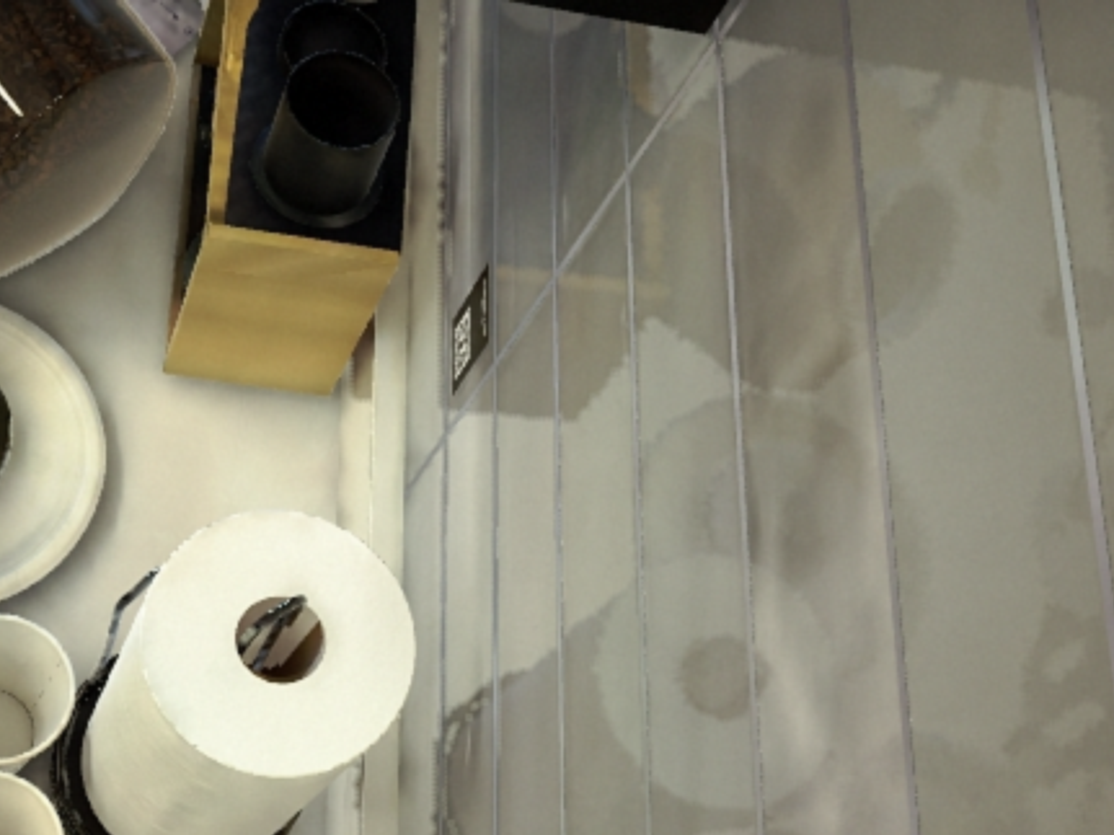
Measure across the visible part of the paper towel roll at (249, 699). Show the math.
Physical size ≈ 12.5 cm
Edge pixels: (145, 594), (330, 780)
Apparent size = √((330 − 145)² + (780 − 594)²) = 262 px
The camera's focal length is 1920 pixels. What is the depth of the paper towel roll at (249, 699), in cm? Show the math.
Depth = focal length × physical size ÷ apparent size = 1920 × 12.5 ÷ 262 = 91.6 cm
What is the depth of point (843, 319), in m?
0.618
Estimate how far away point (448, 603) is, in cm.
107.5
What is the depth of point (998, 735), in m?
0.500
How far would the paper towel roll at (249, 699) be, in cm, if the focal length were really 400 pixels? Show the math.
Depth = focal length × physical size ÷ apparent size = 400 × 12.5 ÷ 262 = 19.1 cm
